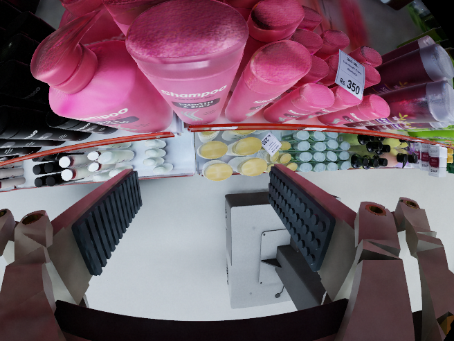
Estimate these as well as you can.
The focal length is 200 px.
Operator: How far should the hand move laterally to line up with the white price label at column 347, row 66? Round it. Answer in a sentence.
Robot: Lining my fingers up with the white price label at column 347, row 66 takes a sideways move of 15 centimeters to the right.
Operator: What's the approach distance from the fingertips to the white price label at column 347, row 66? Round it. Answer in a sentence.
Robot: The approach depth from the fingertips to the white price label at column 347, row 66 is about 8 centimeters.
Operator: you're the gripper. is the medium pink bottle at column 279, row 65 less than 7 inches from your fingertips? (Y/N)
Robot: Y
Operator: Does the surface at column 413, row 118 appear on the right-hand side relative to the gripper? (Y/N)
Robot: Y
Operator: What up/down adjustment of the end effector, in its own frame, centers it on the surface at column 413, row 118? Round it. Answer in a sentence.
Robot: In the gripper frame, the vertical correction needed to align with the surface at column 413, row 118 is 6 centimeters up.
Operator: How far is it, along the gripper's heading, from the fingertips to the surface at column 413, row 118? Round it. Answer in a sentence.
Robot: The fingertips would draw even with the surface at column 413, row 118 after a forward move of 5 centimeters.
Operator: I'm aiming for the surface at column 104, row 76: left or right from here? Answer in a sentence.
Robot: In the photo, the surface at column 104, row 76 is found to the left of the gripper.
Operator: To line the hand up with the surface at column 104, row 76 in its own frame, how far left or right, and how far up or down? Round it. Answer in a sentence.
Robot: The alignment correction needed for the surface at column 104, row 76 in the gripper's frame is 7 centimeters to the left and 7 centimeters up.
